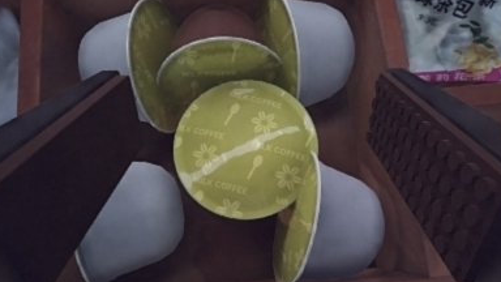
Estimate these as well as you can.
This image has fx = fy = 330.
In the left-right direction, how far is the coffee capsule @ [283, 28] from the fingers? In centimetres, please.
Right: 1.1 centimetres
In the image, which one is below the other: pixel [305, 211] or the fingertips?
Pixel [305, 211]
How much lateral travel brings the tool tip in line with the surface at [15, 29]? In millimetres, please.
Left: 94 millimetres
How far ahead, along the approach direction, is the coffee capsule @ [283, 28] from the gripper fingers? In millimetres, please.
~37 millimetres
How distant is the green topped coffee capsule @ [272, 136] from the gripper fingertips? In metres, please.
~0.025 metres
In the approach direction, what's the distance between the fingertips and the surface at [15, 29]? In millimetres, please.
~47 millimetres
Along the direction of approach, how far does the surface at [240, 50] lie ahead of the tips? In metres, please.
~0.031 metres
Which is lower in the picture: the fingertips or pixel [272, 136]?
Pixel [272, 136]
